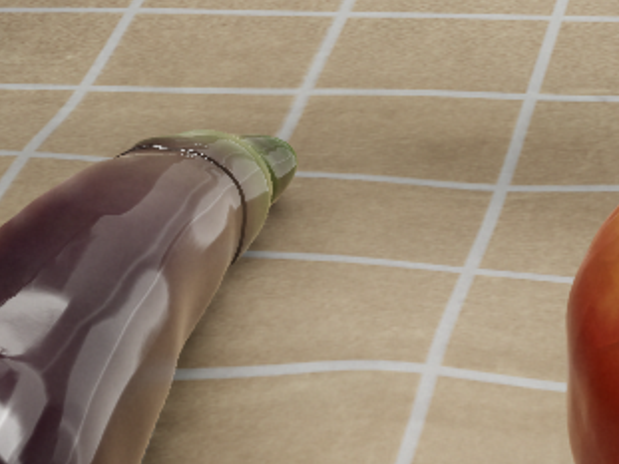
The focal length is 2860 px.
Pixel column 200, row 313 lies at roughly 501 mm from the camera.
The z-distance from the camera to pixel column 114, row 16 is 637 mm.
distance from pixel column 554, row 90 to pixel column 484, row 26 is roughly 36 mm
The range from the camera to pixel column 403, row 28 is 618 mm.
